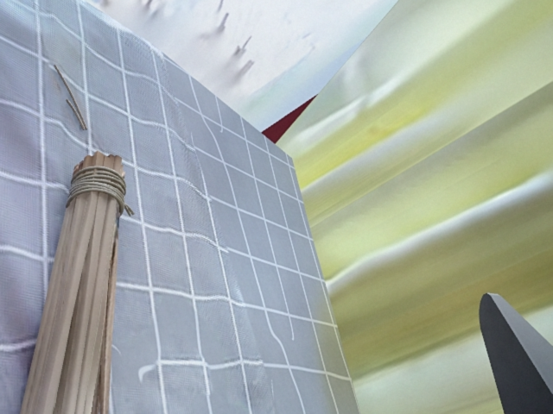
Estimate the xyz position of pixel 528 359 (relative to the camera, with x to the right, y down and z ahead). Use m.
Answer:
(0.034, 0.021, 0.077)

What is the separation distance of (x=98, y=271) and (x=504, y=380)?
0.831 feet

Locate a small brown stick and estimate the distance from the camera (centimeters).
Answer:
(84, 128), 38.4 centimeters

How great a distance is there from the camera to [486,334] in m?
0.093

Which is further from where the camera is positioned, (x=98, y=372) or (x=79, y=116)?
(x=79, y=116)

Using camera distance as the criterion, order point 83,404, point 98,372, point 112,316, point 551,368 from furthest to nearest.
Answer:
point 112,316, point 98,372, point 83,404, point 551,368

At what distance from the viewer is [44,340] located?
27.7cm

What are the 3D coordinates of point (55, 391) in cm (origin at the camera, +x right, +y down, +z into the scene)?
(-10.0, 8.4, 25.6)

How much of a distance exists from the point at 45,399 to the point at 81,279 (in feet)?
0.220

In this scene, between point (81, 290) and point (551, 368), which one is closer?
point (551, 368)

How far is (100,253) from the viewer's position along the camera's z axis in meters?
0.309

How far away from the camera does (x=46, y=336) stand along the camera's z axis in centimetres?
27.7

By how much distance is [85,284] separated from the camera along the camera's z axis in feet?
0.965

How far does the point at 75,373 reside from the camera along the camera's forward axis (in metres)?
0.266

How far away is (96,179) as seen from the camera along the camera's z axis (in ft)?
1.088

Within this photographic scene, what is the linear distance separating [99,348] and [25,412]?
0.044 m

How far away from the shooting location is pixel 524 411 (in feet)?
0.256

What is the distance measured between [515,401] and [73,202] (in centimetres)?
29.4
